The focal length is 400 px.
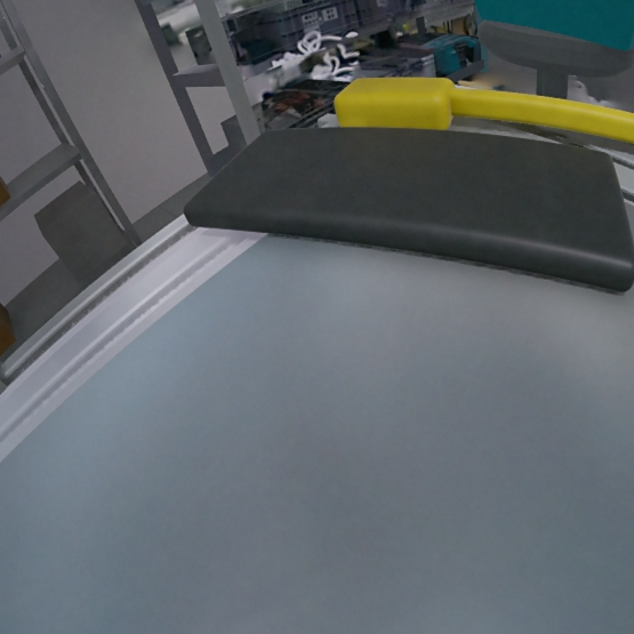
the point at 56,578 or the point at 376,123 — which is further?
the point at 376,123

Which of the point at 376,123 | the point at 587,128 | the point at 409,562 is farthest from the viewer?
the point at 376,123

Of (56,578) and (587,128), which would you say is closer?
(56,578)

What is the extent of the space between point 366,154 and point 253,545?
0.136 metres

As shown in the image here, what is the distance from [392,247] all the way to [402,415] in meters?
0.055

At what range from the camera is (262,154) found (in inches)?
6.58

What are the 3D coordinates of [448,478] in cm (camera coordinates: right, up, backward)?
(2.8, -3.3, -7.6)

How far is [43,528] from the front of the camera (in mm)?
84

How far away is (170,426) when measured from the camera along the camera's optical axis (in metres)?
0.099

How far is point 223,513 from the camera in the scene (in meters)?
0.081

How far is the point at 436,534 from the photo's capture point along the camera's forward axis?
0.069 metres

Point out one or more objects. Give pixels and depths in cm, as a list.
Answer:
- yellow brush (358, 111): 18.4 cm
- dark grey rectangular slab (379, 190): 12.7 cm

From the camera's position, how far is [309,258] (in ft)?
0.429

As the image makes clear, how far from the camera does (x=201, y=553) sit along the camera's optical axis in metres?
0.075

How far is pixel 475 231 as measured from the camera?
10.5 centimetres

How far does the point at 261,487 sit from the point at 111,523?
4.2 cm

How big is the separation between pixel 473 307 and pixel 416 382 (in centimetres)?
2.8

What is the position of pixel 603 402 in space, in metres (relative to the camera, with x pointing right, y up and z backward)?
(0.068, -0.020, -0.076)
